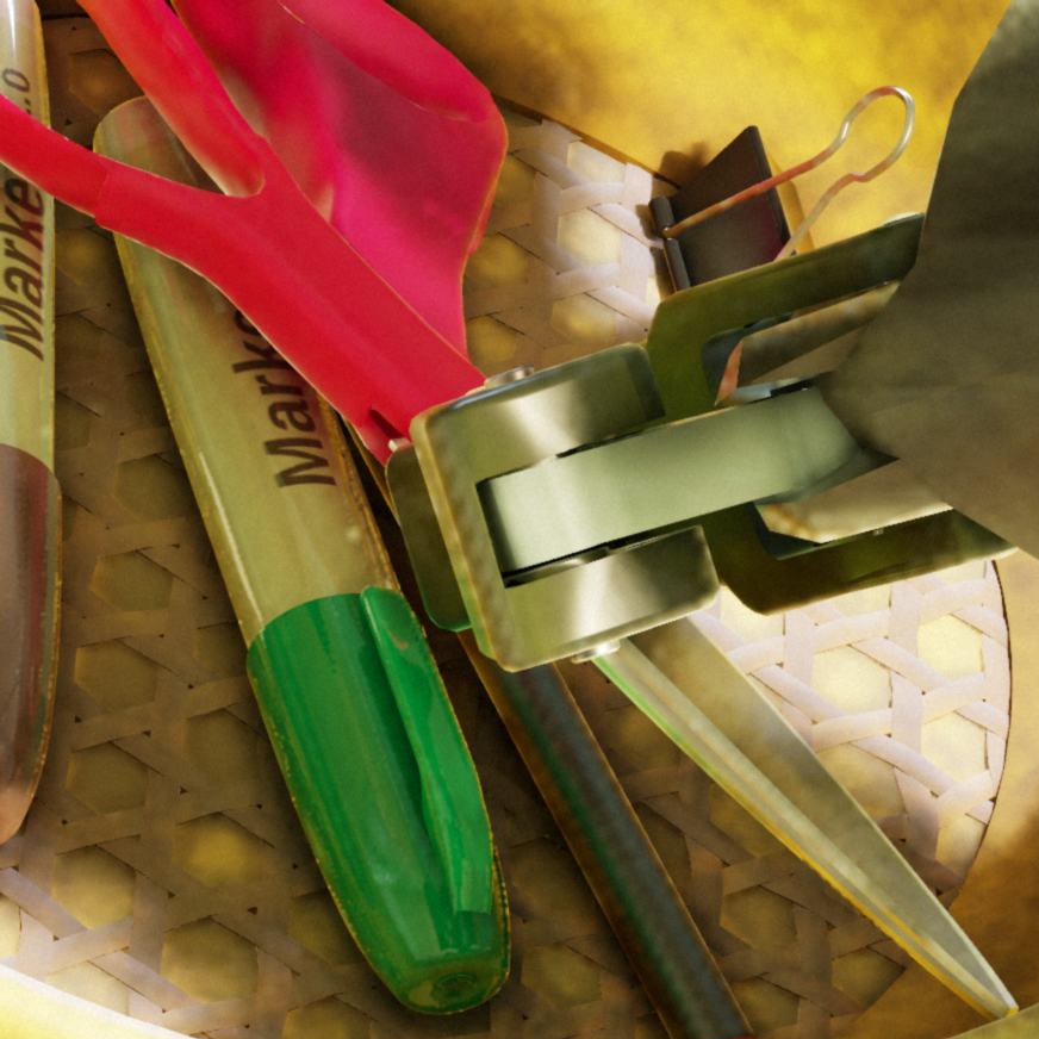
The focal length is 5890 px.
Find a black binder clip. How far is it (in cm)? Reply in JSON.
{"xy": [758, 229], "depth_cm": 74.6}
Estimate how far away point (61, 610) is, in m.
0.69
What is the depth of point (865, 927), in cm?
69.3
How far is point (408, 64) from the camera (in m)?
0.75
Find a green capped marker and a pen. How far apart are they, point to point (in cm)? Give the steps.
Green capped marker: at (327, 599), depth ≈ 67.7 cm
Pen: at (641, 882), depth ≈ 67.8 cm
Offset in the image plane ≈ 4.9 cm
Depth offset = 67.8 - 67.7 = 0.1 cm
Distance = √(offset in the image plane² + depth offset²) = √(4.9² + 0.1²) = 4.9 cm
